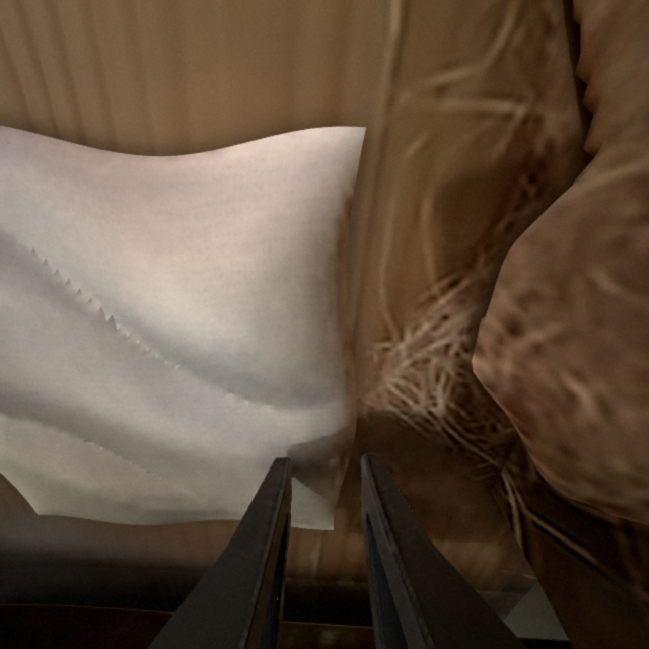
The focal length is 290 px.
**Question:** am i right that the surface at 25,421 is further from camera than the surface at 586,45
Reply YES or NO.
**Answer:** YES.

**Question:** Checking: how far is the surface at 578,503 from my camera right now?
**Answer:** Roughly 3.1 inches.

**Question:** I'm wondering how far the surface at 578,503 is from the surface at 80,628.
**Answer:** Roughly 7.8 inches.

